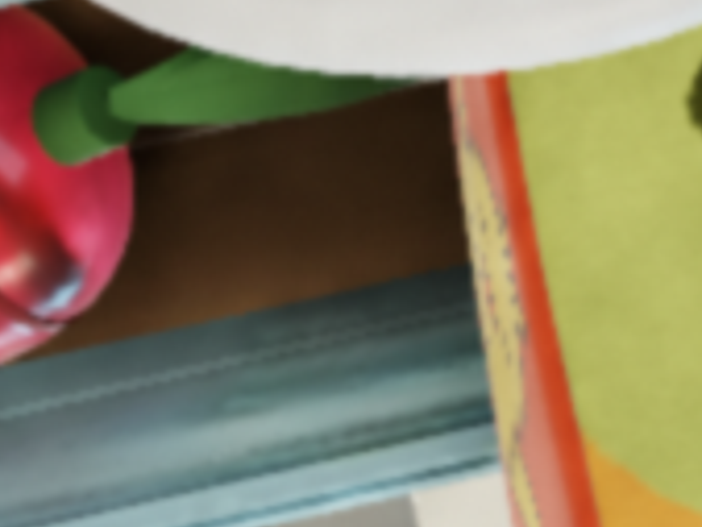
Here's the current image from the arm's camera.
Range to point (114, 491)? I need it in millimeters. 305 mm
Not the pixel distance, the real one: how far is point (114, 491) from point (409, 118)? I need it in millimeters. 63 mm
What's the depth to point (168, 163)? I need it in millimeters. 315 mm
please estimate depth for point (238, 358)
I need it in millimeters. 314 mm
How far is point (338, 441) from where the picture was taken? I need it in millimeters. 302 mm
